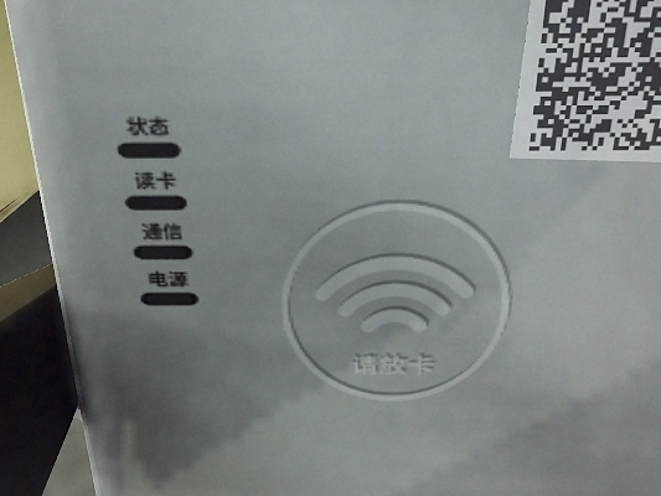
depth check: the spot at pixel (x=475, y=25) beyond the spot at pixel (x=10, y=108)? no
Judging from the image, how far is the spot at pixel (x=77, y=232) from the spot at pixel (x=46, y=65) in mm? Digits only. 19
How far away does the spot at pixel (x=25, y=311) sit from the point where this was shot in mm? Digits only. 86
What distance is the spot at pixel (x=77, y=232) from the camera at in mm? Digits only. 85
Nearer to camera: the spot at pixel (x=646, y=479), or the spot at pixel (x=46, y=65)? spot at pixel (x=46, y=65)
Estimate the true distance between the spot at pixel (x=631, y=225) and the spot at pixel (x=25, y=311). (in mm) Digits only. 69
